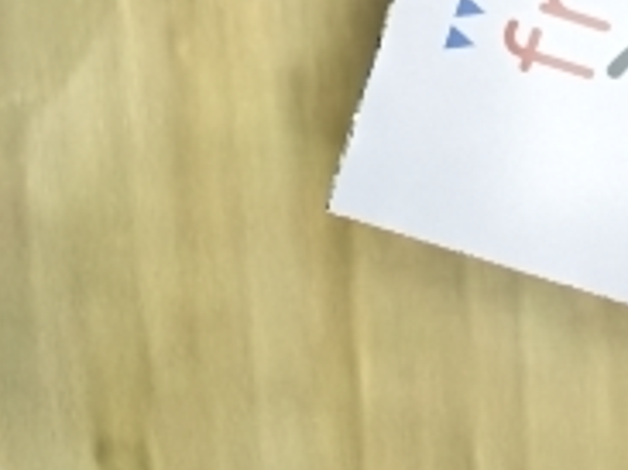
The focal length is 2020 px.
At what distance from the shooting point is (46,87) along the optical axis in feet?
0.941

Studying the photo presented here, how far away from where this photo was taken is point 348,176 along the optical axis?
25.9cm

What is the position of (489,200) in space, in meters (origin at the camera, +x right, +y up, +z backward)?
(0.022, 0.004, -0.259)

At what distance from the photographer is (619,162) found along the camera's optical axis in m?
0.257

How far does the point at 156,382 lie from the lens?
11.73 inches

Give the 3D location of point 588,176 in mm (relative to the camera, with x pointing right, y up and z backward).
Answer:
(35, 7, -257)

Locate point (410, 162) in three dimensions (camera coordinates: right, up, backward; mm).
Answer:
(12, 9, -258)

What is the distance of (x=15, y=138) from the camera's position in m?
0.289

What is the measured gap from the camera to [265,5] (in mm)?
282

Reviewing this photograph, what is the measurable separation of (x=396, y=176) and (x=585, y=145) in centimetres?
2.4

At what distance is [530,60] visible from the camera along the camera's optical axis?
25.4 cm

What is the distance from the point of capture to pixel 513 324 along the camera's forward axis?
0.293 meters

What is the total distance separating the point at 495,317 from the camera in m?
0.293

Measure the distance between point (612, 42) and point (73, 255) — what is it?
8.7 cm

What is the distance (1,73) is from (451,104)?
69 mm
